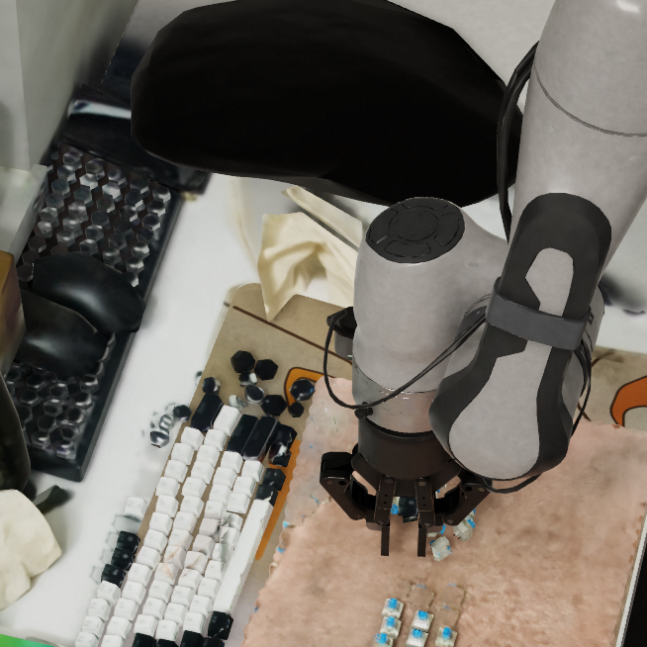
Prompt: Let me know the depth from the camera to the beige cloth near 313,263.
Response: In camera coordinates, the beige cloth near 313,263 has a depth of 8.4ft.

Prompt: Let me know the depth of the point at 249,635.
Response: In camera coordinates, the point at 249,635 has a depth of 7.7ft.

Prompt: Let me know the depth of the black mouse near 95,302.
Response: In camera coordinates, the black mouse near 95,302 has a depth of 8.3ft.

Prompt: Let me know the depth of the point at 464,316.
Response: In camera coordinates, the point at 464,316 has a depth of 7.0ft.

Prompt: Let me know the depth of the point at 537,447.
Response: In camera coordinates, the point at 537,447 has a depth of 6.7ft.

